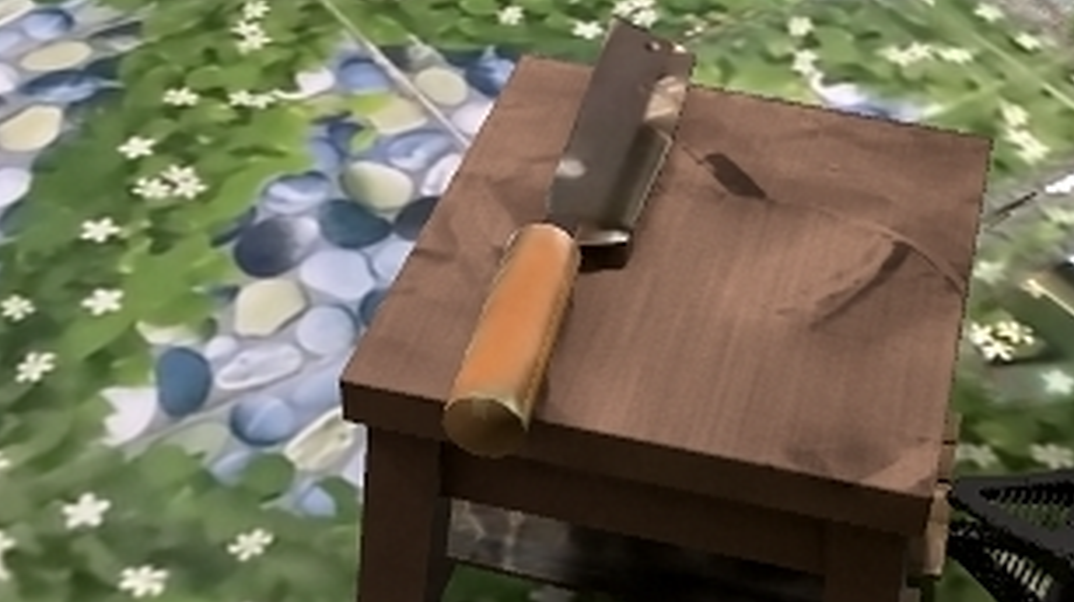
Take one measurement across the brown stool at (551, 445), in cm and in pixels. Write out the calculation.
Actual size ≈ 23.9 cm
Endpoints: (343, 411), (929, 509)
Apparent size = √((929 − 343)² + (509 − 411)²) = 594 px
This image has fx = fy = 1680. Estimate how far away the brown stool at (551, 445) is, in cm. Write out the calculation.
Distance = focal length × actual size ÷ apparent size = 1680 × 23.9 ÷ 594 = 67.6 cm
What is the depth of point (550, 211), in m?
0.745
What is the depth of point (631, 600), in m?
0.802
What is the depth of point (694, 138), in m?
0.814
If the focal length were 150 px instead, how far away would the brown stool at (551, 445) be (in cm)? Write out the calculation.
Distance = focal length × actual size ÷ apparent size = 150 × 23.9 ÷ 594 = 6.0 cm
